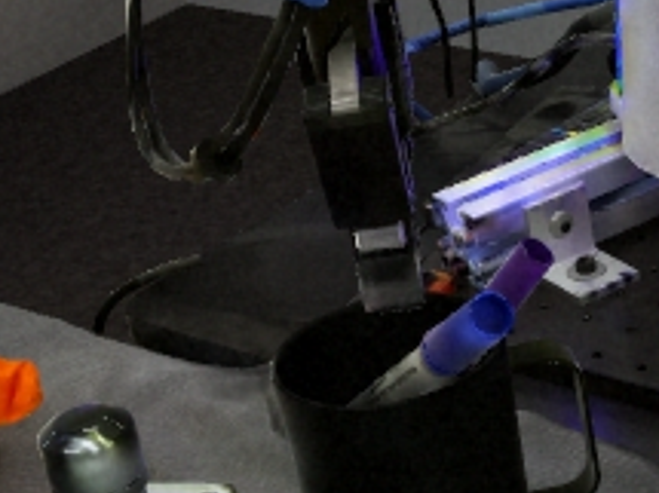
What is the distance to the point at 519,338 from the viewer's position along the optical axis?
97.7 cm

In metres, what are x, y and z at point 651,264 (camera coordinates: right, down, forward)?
(0.152, 0.009, 1.018)

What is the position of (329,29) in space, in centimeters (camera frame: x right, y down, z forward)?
(0.0, -7.0, 70.4)

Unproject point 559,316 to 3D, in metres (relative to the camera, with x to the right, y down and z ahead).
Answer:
(0.105, 0.032, 0.989)

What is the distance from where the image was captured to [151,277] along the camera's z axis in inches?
44.20

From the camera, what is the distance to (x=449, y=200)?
3.354ft

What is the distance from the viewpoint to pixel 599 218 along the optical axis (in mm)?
1037

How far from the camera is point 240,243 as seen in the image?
115.6 centimetres

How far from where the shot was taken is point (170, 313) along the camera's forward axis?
1.095 metres

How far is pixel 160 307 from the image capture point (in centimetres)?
110.4

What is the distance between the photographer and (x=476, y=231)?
100.3 cm

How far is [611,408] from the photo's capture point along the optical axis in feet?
3.046
